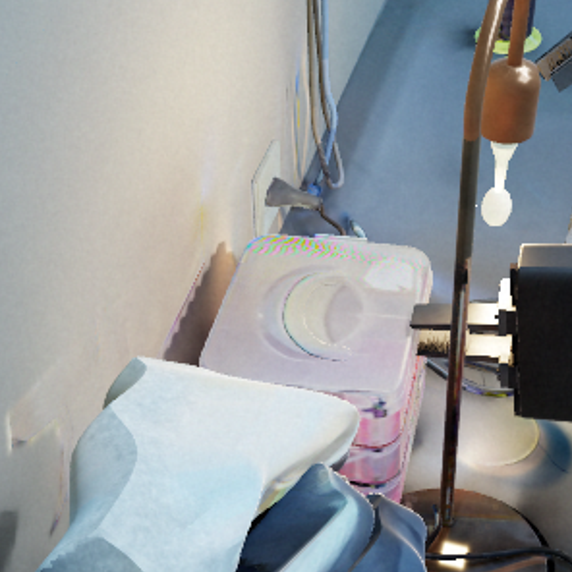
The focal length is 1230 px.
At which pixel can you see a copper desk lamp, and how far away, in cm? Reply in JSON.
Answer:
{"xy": [503, 105], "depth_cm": 83.4}

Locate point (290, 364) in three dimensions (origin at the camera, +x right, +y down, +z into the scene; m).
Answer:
(0.003, 0.057, 0.895)

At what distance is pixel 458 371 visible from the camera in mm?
840

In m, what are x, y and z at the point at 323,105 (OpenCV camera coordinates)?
(0.038, -0.186, 1.285)

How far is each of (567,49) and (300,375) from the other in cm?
51.3

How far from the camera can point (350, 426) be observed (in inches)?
26.61

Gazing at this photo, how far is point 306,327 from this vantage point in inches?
36.38

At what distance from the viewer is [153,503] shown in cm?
57.1

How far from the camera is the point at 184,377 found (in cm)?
65.6

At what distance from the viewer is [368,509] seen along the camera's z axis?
2.047 feet

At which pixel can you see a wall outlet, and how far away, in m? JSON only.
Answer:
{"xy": [265, 176], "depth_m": 1.123}

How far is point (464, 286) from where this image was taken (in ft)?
2.59

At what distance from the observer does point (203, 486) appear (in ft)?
1.93
